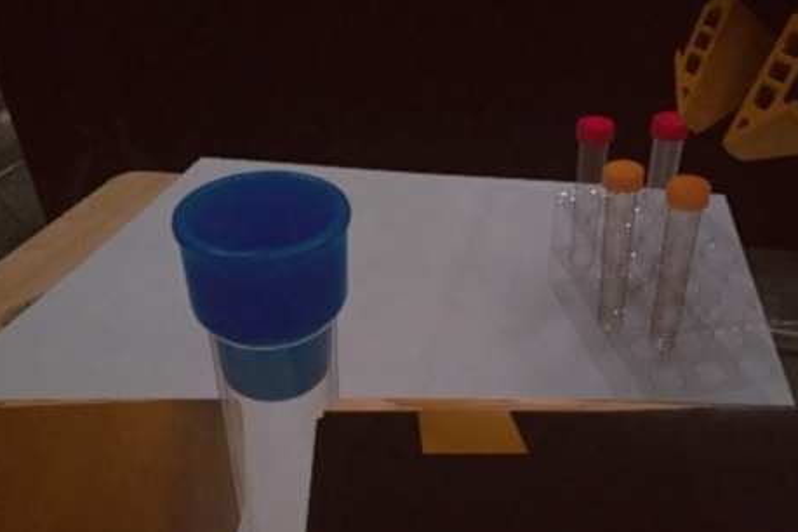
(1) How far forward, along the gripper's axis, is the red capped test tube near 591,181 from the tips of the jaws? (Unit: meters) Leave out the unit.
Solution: 0.34
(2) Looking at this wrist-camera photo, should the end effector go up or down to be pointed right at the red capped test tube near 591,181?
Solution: up
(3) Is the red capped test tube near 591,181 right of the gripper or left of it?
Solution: right
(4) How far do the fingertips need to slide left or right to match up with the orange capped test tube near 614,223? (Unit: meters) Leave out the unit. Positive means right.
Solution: 0.14
